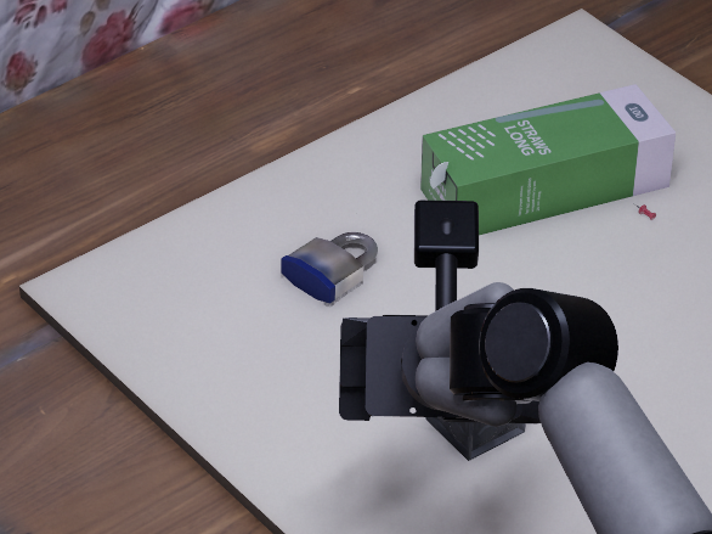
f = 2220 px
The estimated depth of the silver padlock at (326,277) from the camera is 1.76m.
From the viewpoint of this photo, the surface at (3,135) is 1.95m away.
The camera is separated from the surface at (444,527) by 1.59m.
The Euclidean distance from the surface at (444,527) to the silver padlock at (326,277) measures 0.26m.
